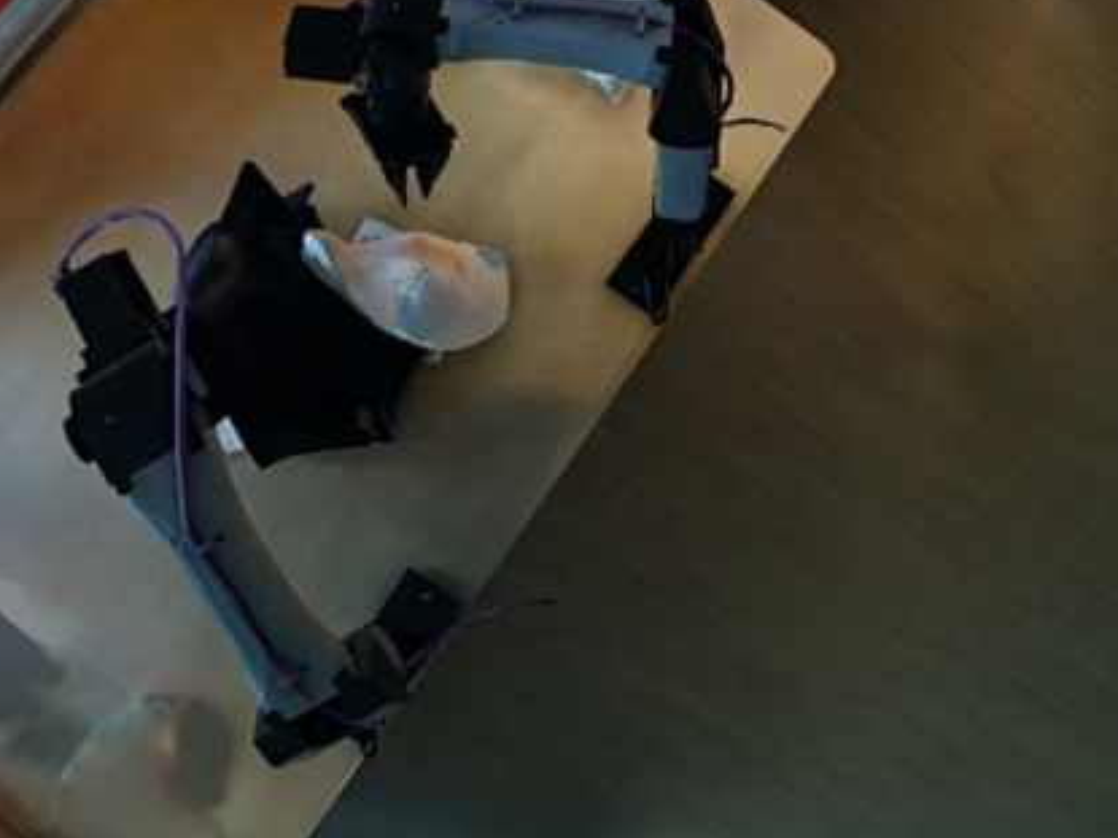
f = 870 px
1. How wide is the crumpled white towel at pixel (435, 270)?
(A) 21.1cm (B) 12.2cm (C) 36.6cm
B
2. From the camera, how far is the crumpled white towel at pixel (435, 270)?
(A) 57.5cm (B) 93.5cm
B
